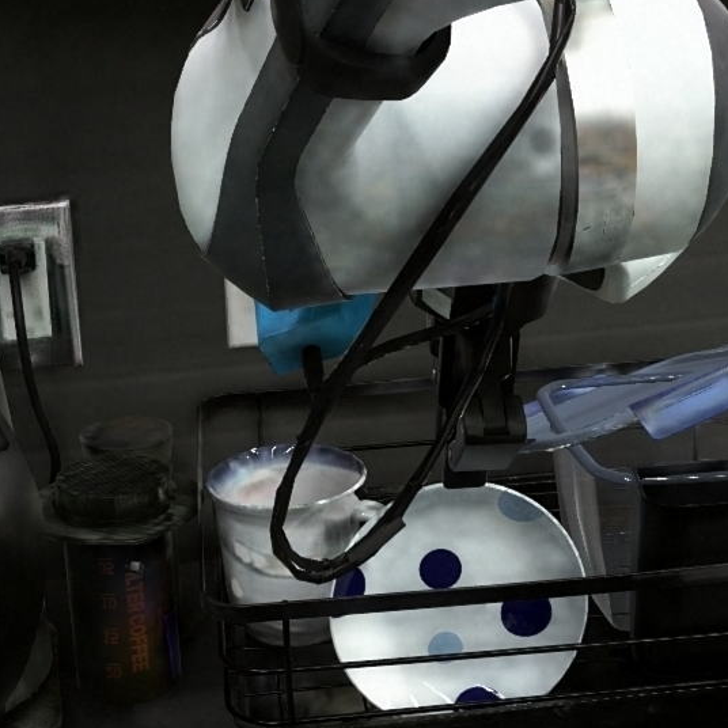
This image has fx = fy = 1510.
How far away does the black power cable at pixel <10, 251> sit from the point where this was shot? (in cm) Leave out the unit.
94.0
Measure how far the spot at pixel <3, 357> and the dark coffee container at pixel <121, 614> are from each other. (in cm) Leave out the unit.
21.1
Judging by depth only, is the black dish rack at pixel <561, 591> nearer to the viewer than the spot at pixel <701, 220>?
No.
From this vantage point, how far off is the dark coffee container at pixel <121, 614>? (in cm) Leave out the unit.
88.1
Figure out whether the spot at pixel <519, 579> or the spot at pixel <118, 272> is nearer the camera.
spot at pixel <519, 579>
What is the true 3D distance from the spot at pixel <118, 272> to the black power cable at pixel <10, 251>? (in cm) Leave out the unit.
8.4
